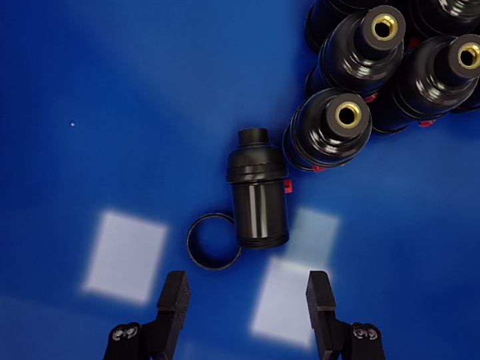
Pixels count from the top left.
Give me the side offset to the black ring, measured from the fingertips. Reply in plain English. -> The sideways correction needed to align the end effector with the black ring is 43 mm left.
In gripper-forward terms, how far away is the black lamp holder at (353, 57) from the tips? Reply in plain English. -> Only counting the approach direction, the black lamp holder at (353, 57) is forward of the fingertip plane by 63 mm.
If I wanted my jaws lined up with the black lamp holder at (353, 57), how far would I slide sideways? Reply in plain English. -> The lateral offset of the black lamp holder at (353, 57) from the gripper fingertips is 50 mm right.
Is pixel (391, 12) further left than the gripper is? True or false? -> False
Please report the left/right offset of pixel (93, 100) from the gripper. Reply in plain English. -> Compared with the fingertips, pixel (93, 100) sits off to the side by 112 mm left.
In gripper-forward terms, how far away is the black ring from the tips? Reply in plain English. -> Measured along the approach axis, the fingertips are short of the black ring by 53 mm.
